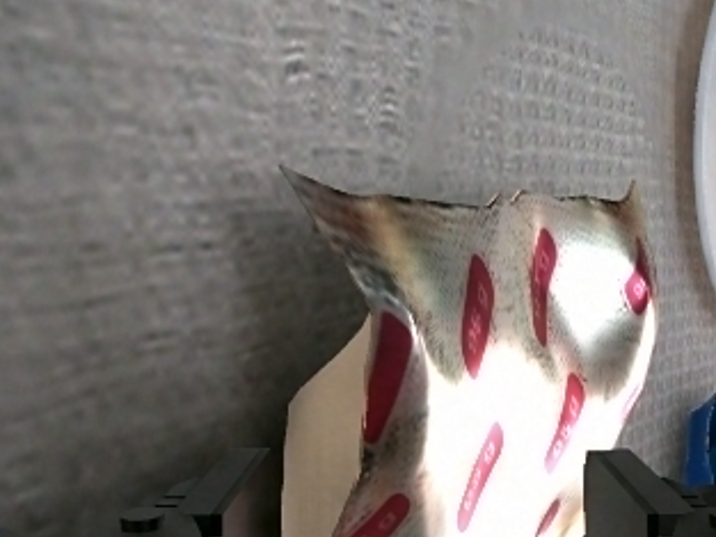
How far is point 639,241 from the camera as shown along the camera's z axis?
217 mm

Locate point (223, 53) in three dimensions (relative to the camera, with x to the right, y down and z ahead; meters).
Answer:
(-0.025, -0.040, 0.158)

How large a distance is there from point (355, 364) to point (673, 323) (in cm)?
24.5

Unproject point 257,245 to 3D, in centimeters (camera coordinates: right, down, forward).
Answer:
(-1.9, -0.5, 16.7)

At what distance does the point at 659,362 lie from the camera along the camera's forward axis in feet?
1.12

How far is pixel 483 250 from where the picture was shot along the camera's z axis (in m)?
0.16

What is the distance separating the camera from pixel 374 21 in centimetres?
19.4

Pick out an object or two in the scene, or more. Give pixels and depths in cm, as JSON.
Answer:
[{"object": "foil packet", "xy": [508, 305], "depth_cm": 17.0}]

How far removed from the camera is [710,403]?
14.18 inches

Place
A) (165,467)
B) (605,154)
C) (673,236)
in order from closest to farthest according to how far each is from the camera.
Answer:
(165,467)
(605,154)
(673,236)

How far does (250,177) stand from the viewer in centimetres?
16.5

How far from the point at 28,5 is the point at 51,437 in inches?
2.54

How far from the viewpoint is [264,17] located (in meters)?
0.17

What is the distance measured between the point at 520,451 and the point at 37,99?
0.362 feet

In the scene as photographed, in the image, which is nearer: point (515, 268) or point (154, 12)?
point (154, 12)

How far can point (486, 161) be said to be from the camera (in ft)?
0.76

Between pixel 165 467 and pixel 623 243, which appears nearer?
pixel 165 467

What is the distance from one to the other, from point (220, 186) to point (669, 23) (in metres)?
0.26
